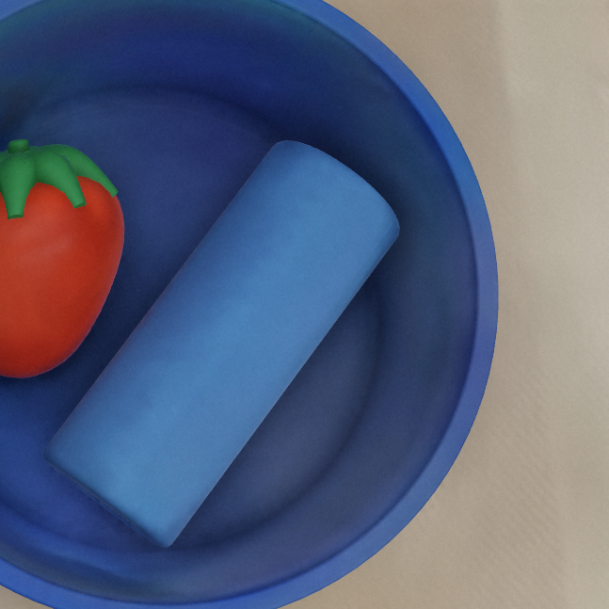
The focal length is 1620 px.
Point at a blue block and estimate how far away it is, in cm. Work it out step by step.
Pixel: (133, 459)
Endpoints: (101, 505), (352, 170)
Size in the image = sqrt((352 - 101)^2 + (505 - 170)^2) = 419 px
Actual size: about 7.7 cm
Depth = focal length * actual size / size in the image = 1620 * 7.7 / 419 = 29.8 cm
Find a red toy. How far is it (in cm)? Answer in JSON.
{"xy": [25, 258], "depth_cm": 29.4}
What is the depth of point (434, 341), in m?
0.307
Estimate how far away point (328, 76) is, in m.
0.309
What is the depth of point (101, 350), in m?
0.332
